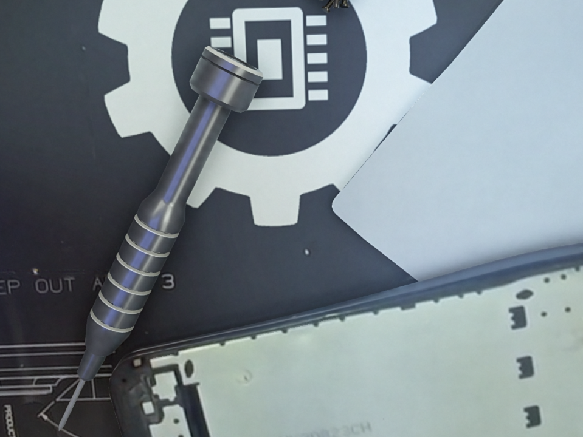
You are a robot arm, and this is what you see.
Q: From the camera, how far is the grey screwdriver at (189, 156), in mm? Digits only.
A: 173
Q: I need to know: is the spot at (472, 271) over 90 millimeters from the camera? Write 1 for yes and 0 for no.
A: 1
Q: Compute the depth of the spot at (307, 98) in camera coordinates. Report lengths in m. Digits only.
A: 0.182
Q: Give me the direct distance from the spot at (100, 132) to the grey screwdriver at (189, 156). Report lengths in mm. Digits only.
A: 29
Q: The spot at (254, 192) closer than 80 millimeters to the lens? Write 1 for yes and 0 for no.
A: 0
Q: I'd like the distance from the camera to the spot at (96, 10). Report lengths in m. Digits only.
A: 0.177
